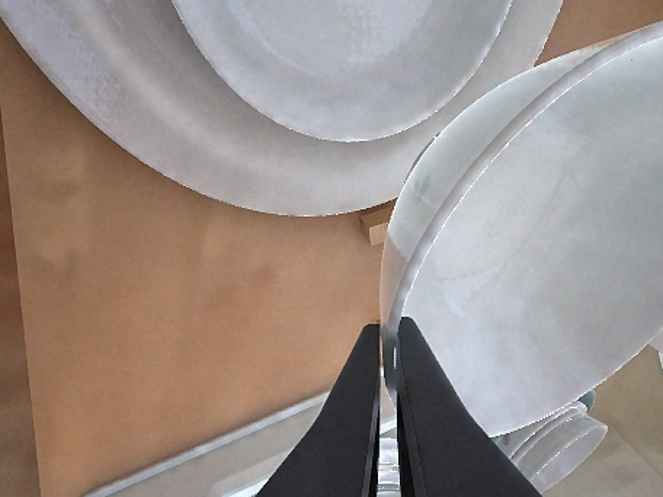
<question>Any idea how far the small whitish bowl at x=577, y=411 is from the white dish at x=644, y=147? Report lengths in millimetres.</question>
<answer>around 367 millimetres</answer>
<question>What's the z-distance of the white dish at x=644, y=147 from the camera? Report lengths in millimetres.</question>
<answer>around 113 millimetres</answer>
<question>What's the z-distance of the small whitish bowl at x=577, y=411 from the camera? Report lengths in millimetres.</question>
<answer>around 381 millimetres</answer>
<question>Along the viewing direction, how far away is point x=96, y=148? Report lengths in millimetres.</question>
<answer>around 217 millimetres</answer>
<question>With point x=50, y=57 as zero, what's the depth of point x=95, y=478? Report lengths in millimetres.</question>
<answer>around 164 millimetres</answer>
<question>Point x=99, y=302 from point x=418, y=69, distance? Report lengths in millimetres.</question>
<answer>around 222 millimetres</answer>
